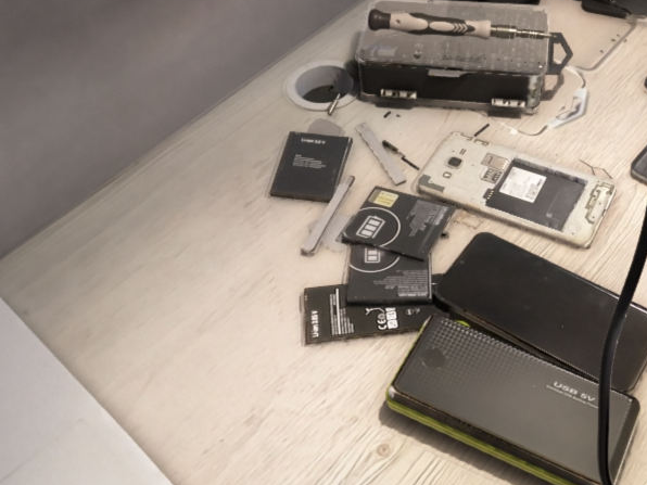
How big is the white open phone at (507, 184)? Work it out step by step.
Physical span ~ 14.8 cm
Edge pixels: (431, 159), (604, 217)
Span in pixels = sqrt((604 - 431)**2 + (217 - 159)**2) = 182 px
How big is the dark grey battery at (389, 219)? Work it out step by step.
Physical span ~ 6.9 cm
Edge pixels: (359, 210), (440, 234)
Span in pixels = sqrt((440 - 359)**2 + (234 - 210)**2) = 84 px
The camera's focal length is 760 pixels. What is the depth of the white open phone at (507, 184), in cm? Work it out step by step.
Depth = focal length * physical span / span in pixels = 760 * 14.8 / 182 = 61.8 cm
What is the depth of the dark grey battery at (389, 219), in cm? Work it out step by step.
Depth = focal length * physical span / span in pixels = 760 * 6.9 / 84 = 62.4 cm
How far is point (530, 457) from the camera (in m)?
0.451
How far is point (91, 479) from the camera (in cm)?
45.8
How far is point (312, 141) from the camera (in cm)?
64.8
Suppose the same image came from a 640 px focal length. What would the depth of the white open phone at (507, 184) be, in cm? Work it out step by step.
Depth = focal length * physical span / span in pixels = 640 * 14.8 / 182 = 52.0 cm
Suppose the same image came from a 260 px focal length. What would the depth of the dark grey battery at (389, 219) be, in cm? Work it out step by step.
Depth = focal length * physical span / span in pixels = 260 * 6.9 / 84 = 21.4 cm
